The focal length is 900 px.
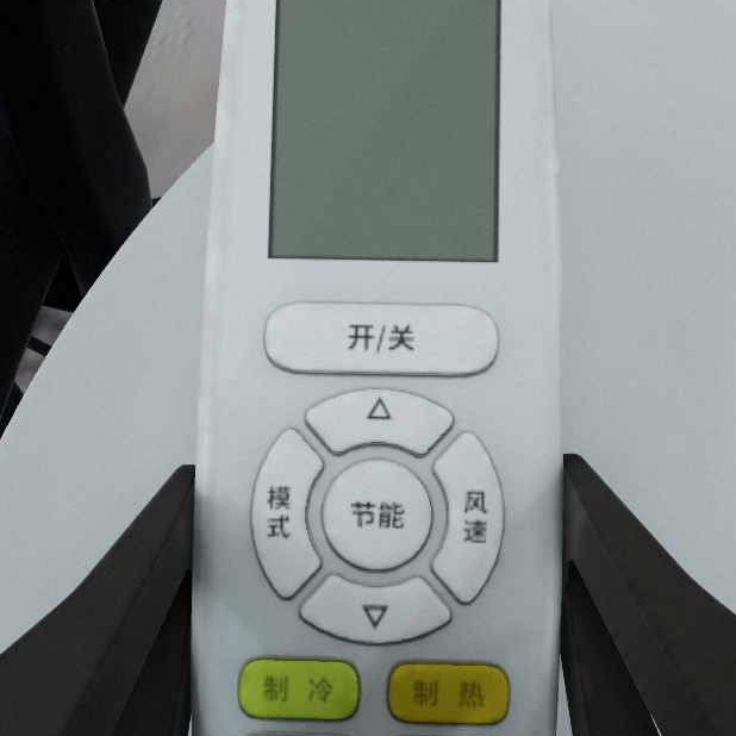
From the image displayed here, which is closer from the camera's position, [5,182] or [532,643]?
[532,643]

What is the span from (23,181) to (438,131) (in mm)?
382

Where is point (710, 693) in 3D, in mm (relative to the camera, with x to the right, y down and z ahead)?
(30, 29, 79)

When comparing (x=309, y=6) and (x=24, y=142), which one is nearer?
(x=309, y=6)

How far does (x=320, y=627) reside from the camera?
0.394 ft

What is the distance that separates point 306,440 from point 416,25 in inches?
2.39

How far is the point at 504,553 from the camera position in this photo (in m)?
0.121

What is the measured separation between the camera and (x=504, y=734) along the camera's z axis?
11.9 cm

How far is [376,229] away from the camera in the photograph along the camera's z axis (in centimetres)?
12.5

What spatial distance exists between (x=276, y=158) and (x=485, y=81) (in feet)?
0.103

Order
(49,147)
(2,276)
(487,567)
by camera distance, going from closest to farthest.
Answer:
1. (487,567)
2. (49,147)
3. (2,276)

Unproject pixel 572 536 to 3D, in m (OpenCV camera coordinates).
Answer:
(0.027, 0.022, 0.118)

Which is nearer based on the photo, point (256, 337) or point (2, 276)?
point (256, 337)

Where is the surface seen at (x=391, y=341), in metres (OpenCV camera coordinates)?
(0.003, -0.004, 0.123)

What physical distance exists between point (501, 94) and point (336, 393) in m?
0.048

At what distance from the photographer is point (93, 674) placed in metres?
0.086

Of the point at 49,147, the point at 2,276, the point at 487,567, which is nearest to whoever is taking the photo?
the point at 487,567

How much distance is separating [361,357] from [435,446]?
0.052 feet

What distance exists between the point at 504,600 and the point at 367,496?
0.023 m

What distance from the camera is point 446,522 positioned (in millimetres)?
122

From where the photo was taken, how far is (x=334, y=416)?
12.2cm

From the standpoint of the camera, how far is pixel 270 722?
0.394 ft

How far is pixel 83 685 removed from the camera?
84mm
